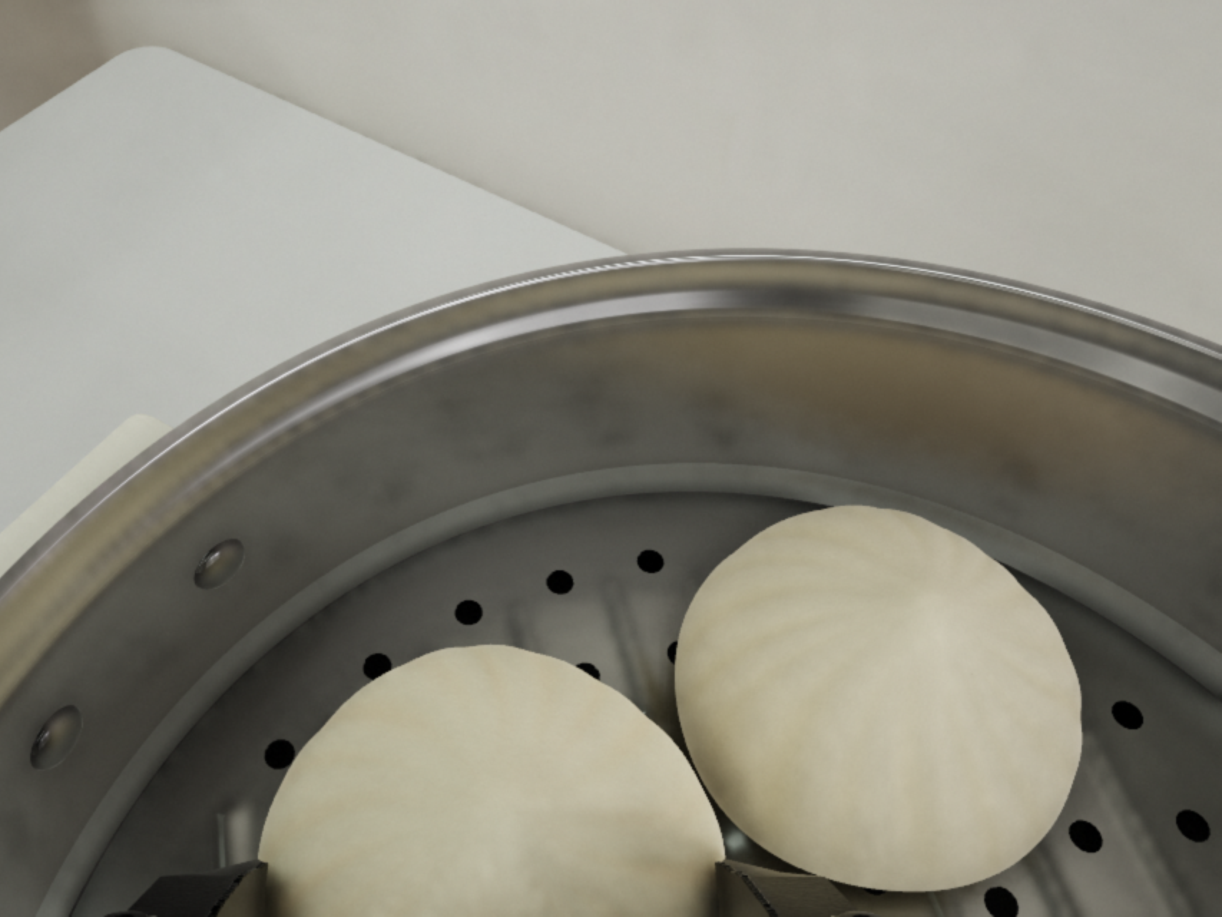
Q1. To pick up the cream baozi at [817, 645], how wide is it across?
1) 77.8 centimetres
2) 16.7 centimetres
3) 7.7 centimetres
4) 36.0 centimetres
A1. 3)

